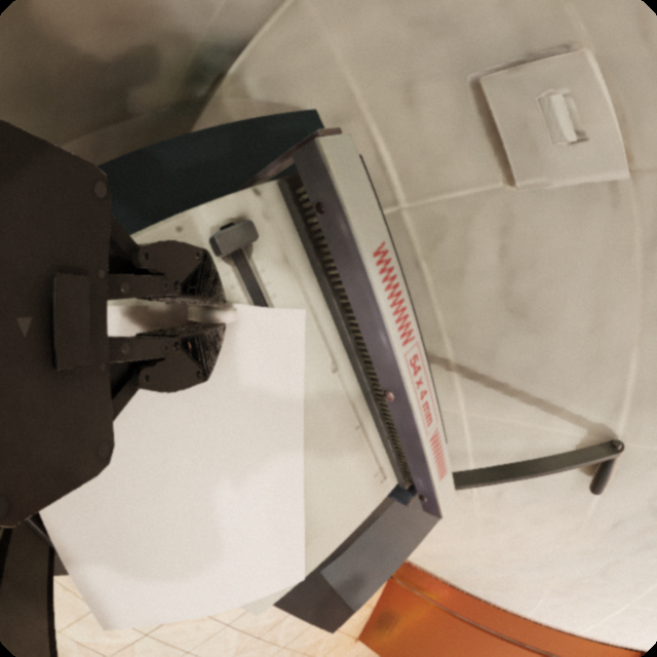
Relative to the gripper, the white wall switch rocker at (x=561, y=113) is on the right.
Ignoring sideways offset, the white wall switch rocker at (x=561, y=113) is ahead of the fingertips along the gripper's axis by 0.8cm.
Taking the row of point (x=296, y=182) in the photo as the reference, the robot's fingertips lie below it.
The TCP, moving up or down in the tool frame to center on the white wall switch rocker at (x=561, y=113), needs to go 17.3cm up.
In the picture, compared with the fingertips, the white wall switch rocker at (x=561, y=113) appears higher.
